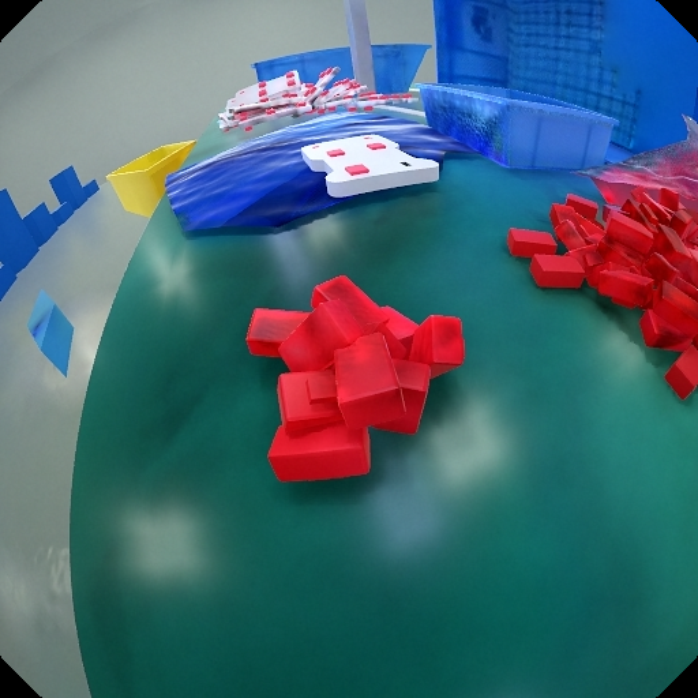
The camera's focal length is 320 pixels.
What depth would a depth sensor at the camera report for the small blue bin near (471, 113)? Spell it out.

twenty-one centimetres

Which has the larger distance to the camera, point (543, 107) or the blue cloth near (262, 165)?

the blue cloth near (262, 165)

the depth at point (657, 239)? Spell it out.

eight centimetres

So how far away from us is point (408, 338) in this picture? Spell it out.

eight centimetres

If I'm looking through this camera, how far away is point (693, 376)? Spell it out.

six centimetres

